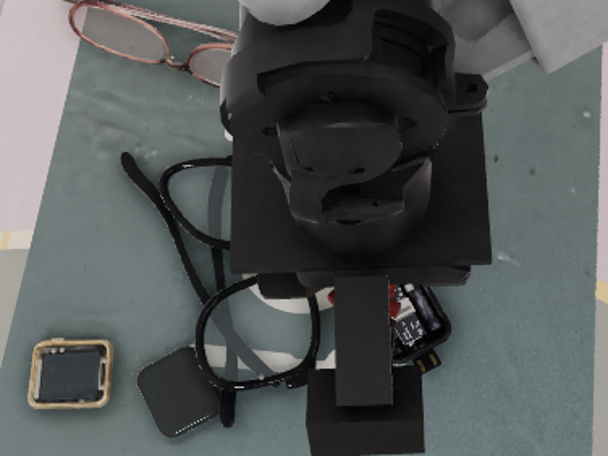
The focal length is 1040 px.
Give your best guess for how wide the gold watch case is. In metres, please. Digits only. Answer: 0.042
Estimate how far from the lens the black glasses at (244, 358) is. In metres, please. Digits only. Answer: 0.539
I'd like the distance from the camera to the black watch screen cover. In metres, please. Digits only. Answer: 0.539
